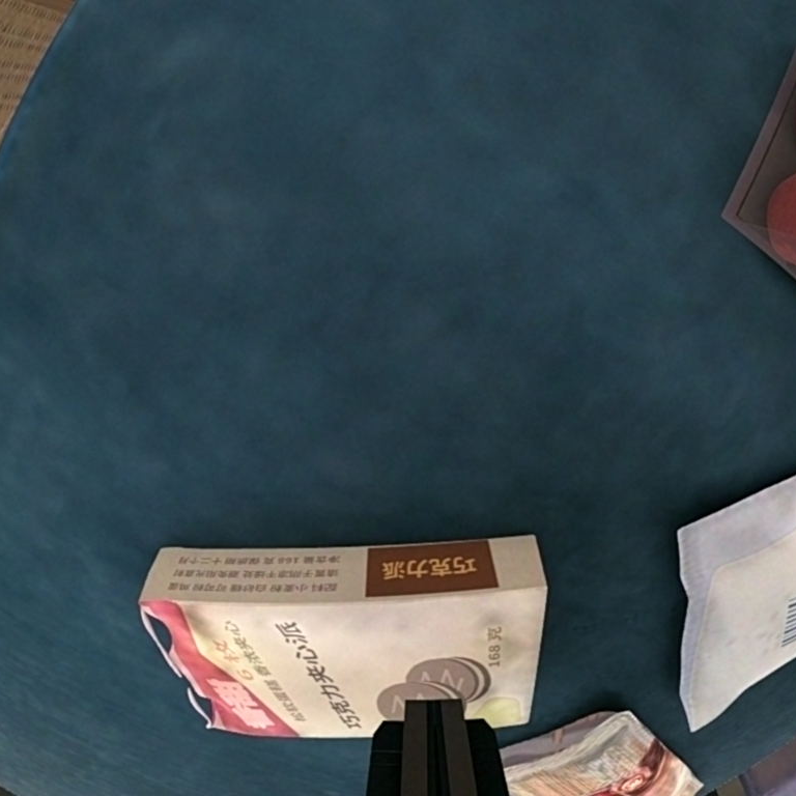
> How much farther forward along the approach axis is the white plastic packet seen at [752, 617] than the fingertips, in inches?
Roughly 4 in.
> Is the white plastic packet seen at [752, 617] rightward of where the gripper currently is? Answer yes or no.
yes
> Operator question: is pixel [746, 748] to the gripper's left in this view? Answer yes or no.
no
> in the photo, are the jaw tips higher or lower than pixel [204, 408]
In the photo, the jaw tips appear lower than pixel [204, 408].
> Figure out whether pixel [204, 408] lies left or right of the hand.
For pixel [204, 408], it's left.
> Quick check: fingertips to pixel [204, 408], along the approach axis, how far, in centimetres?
Still 8 cm.
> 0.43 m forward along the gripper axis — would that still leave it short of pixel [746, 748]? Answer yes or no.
no
